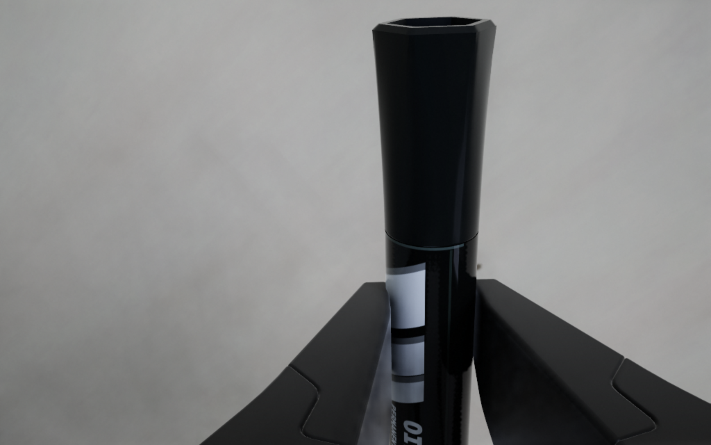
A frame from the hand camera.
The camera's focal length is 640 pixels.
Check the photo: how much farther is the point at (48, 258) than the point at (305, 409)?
My estimate is 190mm.
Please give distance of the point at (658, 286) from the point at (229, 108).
That's roughly 143mm.
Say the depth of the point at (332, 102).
Depth: 196mm.
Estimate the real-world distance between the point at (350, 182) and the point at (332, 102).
Looks like 26mm.
